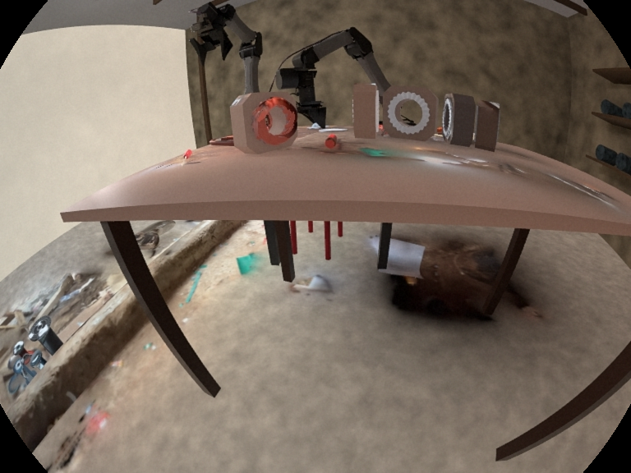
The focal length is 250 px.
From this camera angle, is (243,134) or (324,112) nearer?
(243,134)

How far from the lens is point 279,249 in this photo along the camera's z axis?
120.9cm

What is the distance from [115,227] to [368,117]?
0.589 m

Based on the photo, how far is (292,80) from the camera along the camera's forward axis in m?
0.676

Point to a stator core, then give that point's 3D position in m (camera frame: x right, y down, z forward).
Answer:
[367, 126], at (0.119, -0.250, 0.514)

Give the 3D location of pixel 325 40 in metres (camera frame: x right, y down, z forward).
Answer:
(0.036, -0.679, 0.664)

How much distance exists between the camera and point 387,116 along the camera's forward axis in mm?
560

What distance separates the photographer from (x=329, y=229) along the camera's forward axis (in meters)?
1.355

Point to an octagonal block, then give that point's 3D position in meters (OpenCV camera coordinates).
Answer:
(486,129), at (0.416, -0.260, 0.456)

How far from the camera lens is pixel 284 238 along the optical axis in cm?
116.4

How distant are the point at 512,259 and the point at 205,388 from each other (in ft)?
4.239

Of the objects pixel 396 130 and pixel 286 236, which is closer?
pixel 396 130

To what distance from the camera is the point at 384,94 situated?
1.752ft

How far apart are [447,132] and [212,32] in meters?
0.825

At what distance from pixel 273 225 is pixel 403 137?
0.884 meters

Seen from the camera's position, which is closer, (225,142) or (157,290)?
(157,290)

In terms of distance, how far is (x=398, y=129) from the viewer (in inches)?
21.92

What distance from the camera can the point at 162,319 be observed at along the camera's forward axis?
512 millimetres

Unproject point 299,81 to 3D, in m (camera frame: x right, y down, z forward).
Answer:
(-0.053, -0.516, 0.708)
